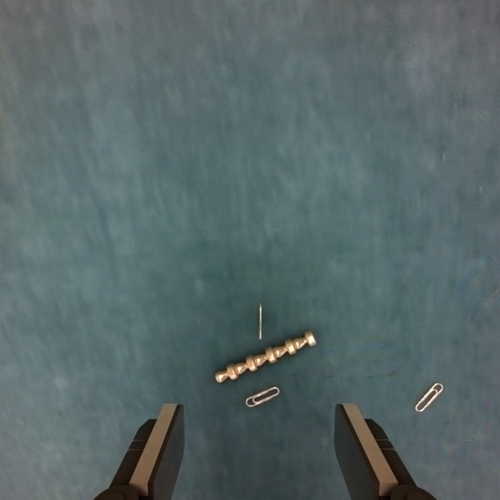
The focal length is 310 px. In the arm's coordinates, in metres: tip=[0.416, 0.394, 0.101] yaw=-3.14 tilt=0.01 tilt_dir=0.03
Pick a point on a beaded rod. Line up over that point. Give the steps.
Beaded rod: at (297, 343)
Where the gripper would land: (256, 317)
Offset right in the picture ~ 0.031 m
Offset up in the picture ~ -0.017 m
Picture right, in the arm's axes = (cos(yaw), sin(yaw)) = (cos(-3.14), sin(-3.14)) = (-1.000, -0.002)
Picture up, in the arm's axes = (-sin(yaw), cos(yaw)) = (0.002, -1.000)
Move = offset right * picture right + offset up * picture up = 0.031 * (-1.000, -0.002) + (-0.017) * (0.002, -1.000) = (-0.031, 0.017) m
Target = tip + move = (0.416, 0.394) + (-0.031, 0.017) = (0.385, 0.411) m
Distance to move = sqrt((-0.031)**2 + 0.017**2) = 0.035 m
Lined up before the move (within 0.02 m)? 0.035 >= 0.02, so no
